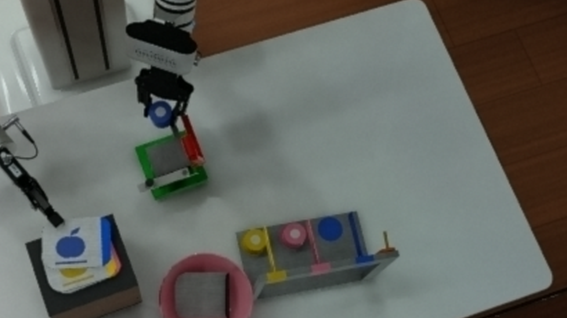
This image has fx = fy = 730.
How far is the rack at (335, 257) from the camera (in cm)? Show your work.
True size ≈ 12.2 cm
Opposite edges: (312, 218), (325, 287)
Size in pixels = √((325 - 312)² + (287 - 218)²) = 70 px
Depth = focal length · true size / size in pixels = 730 · 12.2 / 70 = 127.2 cm
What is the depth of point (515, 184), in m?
2.105
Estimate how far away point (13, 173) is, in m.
1.097
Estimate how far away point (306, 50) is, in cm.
135.6
